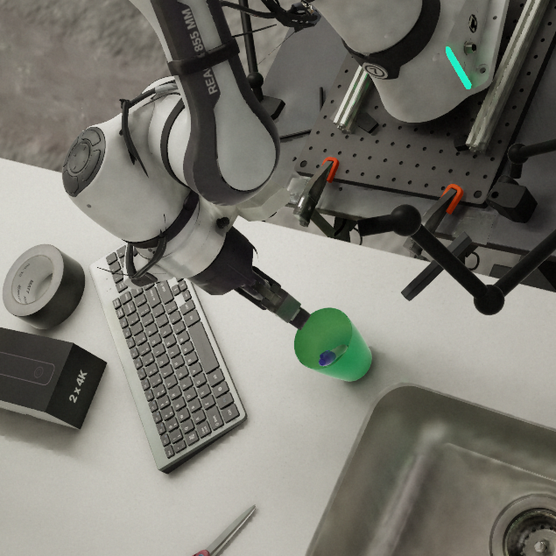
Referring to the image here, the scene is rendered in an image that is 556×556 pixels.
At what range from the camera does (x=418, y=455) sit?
4.930 feet

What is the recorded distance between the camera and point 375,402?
4.608ft

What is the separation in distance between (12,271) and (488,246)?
72.2 centimetres

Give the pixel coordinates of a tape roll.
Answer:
(46,262)

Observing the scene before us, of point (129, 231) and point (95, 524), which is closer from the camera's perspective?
point (129, 231)

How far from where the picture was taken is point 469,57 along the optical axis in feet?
4.924

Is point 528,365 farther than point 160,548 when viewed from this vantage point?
No

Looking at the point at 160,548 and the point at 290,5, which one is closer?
the point at 160,548

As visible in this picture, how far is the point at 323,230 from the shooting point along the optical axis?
5.323 ft

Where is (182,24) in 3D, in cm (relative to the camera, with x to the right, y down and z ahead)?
(-8.4, -22.4, 104.4)

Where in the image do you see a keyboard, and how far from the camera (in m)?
[190,376], 1.547 m

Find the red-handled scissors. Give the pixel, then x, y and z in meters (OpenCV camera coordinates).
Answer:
(213, 549), at (-0.078, 0.328, 1.423)

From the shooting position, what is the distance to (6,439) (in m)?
1.691

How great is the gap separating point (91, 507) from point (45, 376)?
18.8cm

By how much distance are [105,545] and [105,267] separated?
0.406 m

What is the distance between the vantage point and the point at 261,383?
58.97 inches

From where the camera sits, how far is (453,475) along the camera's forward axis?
147.6 centimetres

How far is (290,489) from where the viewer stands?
1410mm

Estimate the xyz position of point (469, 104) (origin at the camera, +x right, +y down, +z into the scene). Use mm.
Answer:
(250, -226, 1538)

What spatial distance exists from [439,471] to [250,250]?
0.416 metres
